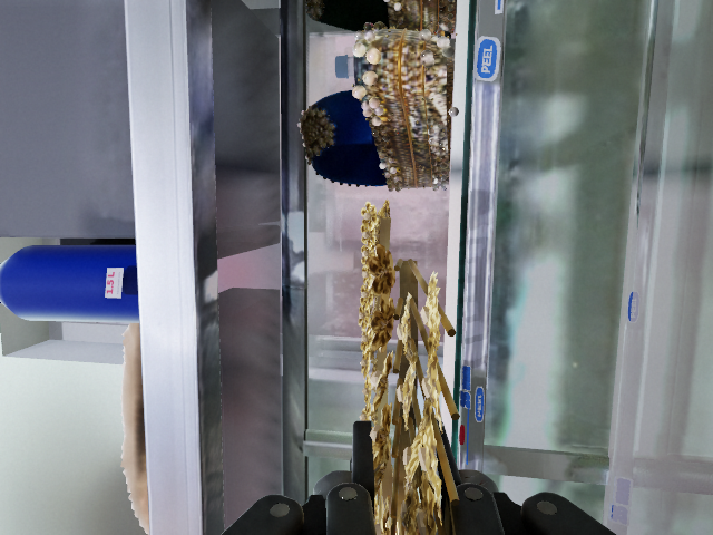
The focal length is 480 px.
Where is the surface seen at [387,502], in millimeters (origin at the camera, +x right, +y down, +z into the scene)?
(11, 81, 167)

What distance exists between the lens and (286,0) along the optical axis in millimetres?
760

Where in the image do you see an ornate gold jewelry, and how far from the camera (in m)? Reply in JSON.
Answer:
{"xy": [394, 490], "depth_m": 0.176}

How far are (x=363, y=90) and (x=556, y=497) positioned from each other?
34.5cm

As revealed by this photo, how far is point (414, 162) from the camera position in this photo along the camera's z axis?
0.57 meters

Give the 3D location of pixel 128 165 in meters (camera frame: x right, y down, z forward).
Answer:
(-0.217, -0.097, 0.459)

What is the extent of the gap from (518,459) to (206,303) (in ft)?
1.96

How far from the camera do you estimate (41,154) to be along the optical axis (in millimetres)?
473

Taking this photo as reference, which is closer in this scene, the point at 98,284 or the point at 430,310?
the point at 430,310

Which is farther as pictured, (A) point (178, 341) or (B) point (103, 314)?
(B) point (103, 314)

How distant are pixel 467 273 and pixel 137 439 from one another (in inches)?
21.32

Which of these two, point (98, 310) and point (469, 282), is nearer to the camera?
point (469, 282)

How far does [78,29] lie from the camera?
1.478 feet

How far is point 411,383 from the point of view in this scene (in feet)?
0.45

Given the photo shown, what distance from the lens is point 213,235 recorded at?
0.44 meters

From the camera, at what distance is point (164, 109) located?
39.4 centimetres

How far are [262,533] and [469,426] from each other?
12.93 inches

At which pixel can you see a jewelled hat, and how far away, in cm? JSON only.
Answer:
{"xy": [408, 81], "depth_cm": 40.1}

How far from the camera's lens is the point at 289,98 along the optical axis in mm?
780
